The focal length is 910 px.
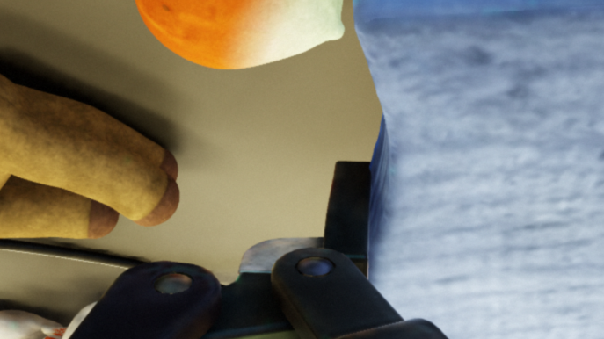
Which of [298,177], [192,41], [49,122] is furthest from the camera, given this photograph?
[298,177]

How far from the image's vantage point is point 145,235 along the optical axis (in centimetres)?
58.5

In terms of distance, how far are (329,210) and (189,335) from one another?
39 mm

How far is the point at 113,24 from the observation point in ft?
1.405

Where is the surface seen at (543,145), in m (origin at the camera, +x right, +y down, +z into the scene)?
(0.035, -0.003, 0.129)

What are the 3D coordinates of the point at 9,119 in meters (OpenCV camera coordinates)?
(-0.134, -0.023, 0.424)

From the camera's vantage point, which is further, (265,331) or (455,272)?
(455,272)

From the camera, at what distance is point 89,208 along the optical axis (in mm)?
491

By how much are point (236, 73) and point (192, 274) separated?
1.120ft

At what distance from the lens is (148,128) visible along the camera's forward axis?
0.493 meters

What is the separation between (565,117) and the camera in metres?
0.125

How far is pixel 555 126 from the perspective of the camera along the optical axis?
4.97 inches

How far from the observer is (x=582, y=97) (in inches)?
4.79

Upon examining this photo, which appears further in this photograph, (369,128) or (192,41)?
(369,128)

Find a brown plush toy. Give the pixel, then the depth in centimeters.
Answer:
[34,145], 42.8 centimeters

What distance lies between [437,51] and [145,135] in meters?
0.395

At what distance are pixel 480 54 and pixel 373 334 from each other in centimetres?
4.0

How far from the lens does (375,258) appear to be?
15.2cm
